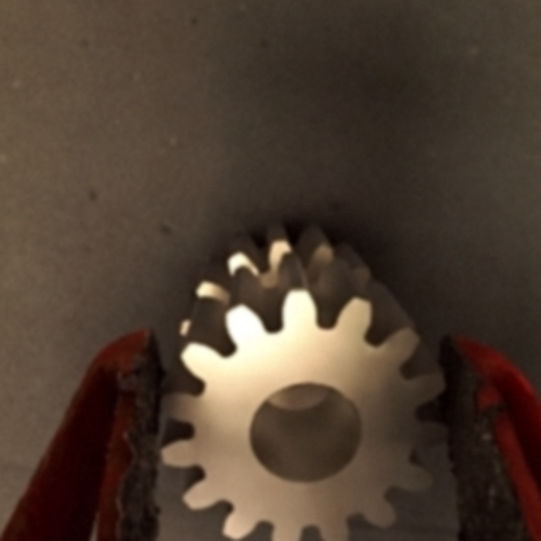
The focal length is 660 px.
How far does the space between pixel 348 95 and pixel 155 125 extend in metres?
0.043

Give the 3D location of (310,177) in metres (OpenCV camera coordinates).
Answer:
(0.009, -0.020, 0.144)

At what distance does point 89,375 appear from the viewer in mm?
85

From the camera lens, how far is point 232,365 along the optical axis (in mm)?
88

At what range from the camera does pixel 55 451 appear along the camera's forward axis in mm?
71

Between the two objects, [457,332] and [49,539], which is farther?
[457,332]

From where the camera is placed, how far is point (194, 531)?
16.3cm

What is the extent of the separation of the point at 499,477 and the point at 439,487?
0.097 metres

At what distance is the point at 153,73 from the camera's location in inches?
5.43

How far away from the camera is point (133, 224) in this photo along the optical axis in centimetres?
14.5

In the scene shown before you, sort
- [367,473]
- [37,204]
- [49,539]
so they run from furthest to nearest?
[37,204], [367,473], [49,539]

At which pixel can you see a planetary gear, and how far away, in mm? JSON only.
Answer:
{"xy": [222, 358], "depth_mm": 88}

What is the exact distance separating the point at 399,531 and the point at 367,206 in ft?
0.284

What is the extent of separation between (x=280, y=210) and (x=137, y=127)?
0.119 ft

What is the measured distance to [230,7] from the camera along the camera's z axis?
13.5 cm

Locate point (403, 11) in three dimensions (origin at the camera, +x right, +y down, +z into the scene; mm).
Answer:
(30, -57, 136)

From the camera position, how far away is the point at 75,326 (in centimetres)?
15.0
